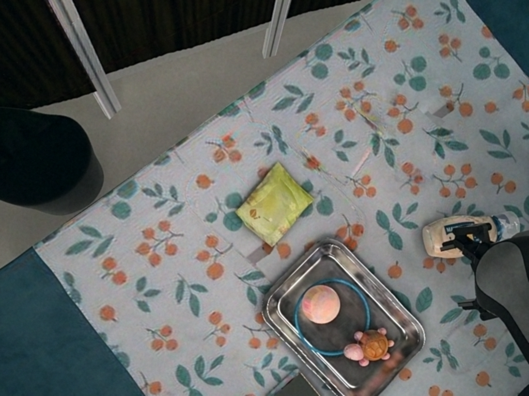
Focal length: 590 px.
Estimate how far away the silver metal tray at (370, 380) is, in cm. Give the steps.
Physical size: about 25.3 cm
Edges: (289, 269), (395, 376)
Apparent size = sqrt((395 - 289)^2 + (376 - 269)^2) = 151 px
Depth = focal length * physical size / apparent size = 590 * 25.3 / 151 = 98.9 cm
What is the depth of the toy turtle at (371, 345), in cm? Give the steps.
Physical size: about 8.0 cm
Edges: (344, 354), (388, 340)
Apparent size = sqrt((388 - 344)^2 + (354 - 340)^2) = 46 px
Depth = focal length * physical size / apparent size = 590 * 8.0 / 46 = 102.6 cm
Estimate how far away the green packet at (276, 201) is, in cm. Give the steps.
Physical size: about 11.6 cm
Edges: (252, 231), (294, 181)
Apparent size = sqrt((294 - 252)^2 + (231 - 181)^2) = 65 px
Depth = focal length * physical size / apparent size = 590 * 11.6 / 65 = 105.3 cm
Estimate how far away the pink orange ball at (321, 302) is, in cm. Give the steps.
Physical size: about 6.2 cm
Edges: (321, 285), (321, 323)
Apparent size = 323 - 285 = 38 px
Depth = focal length * physical size / apparent size = 590 * 6.2 / 38 = 96.3 cm
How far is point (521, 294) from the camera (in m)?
0.624
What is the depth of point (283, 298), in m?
1.023
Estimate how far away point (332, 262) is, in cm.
104.1
